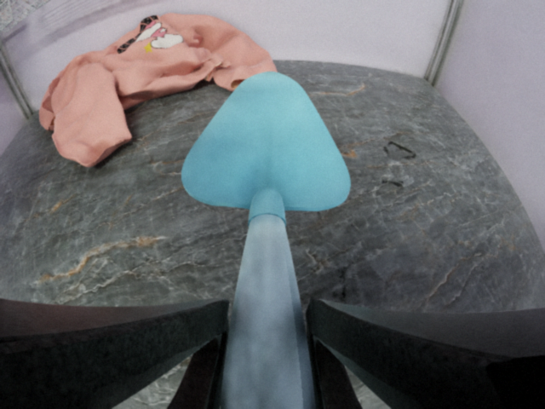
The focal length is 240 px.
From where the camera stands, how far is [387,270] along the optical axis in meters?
0.182

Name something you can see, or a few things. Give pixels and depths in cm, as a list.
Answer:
- light blue utensil [265, 369]: 4.4 cm
- pink sweatshirt [83, 93]: 27.2 cm

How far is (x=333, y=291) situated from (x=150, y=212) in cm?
18.5

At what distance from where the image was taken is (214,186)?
0.093 metres

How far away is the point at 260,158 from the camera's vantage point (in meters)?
0.106

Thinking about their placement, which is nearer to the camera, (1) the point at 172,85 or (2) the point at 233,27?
(1) the point at 172,85

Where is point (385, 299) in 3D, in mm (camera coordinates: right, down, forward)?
(93, 78, 167)

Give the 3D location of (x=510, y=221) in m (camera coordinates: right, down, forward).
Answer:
(0.333, 0.023, 0.208)

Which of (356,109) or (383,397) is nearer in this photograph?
(383,397)

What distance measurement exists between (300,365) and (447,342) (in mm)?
45

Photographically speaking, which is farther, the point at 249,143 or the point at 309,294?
the point at 309,294

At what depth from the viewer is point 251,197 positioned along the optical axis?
9.4 cm

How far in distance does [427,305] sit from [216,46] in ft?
1.795

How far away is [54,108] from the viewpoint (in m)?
0.287

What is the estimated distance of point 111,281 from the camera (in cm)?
17.1

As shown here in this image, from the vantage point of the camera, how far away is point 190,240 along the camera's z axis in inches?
7.79

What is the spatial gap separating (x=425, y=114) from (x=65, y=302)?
568mm

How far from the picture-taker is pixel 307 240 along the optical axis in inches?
7.85
